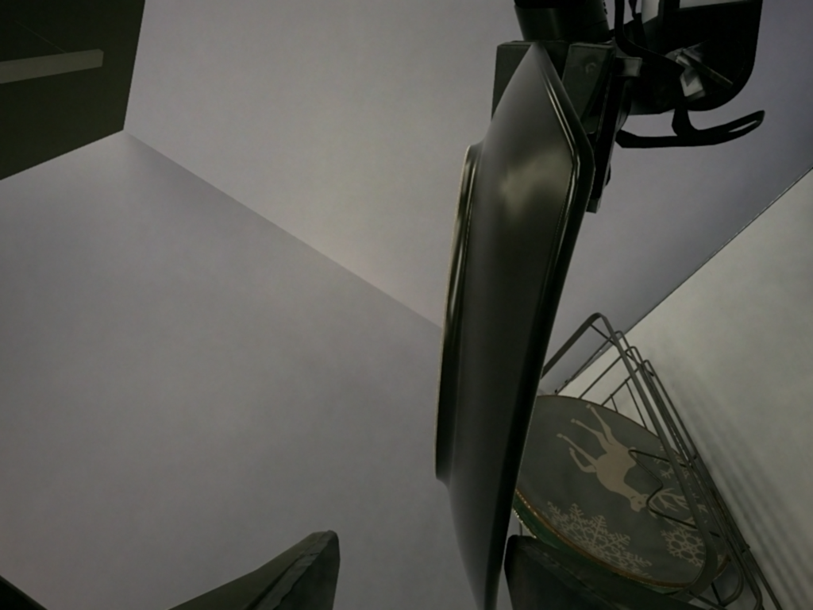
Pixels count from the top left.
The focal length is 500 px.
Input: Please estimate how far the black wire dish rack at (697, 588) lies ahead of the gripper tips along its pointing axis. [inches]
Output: 4.7 inches
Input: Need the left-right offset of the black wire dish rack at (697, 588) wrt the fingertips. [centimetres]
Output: Right: 18.4 centimetres
